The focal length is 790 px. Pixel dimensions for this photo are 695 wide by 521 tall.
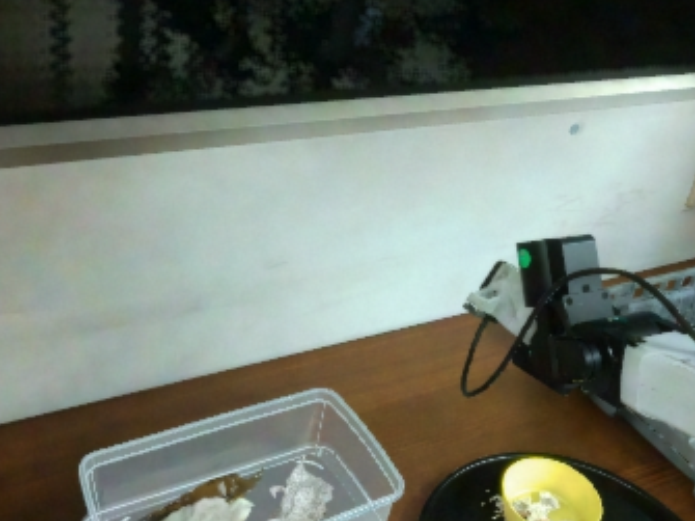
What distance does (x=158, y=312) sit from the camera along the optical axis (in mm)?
1048

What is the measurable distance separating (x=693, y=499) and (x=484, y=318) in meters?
0.461

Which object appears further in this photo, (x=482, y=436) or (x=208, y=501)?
(x=482, y=436)

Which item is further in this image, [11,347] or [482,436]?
[482,436]

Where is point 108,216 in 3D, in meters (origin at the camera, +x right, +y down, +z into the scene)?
(-0.284, -0.053, 0.939)

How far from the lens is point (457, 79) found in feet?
3.770

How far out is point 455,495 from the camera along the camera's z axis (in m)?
1.004

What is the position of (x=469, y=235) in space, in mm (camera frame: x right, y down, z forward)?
(196, -41, 1264)

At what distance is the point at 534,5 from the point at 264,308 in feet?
1.945

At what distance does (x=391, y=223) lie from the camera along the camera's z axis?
45.92 inches

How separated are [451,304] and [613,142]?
384mm

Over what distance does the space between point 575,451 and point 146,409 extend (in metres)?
0.590

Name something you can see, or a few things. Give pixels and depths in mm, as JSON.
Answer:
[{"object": "yellow bowl", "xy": [567, 484], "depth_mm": 1007}, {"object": "brown crumpled scrap", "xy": [229, 482], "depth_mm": 917}, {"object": "crumpled tissue", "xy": [297, 490], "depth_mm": 949}]

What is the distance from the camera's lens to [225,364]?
45.39 inches

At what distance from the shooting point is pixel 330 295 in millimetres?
1184

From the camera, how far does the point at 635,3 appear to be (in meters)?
1.244

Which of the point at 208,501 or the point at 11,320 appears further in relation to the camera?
the point at 11,320

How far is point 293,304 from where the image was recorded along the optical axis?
115.6 centimetres
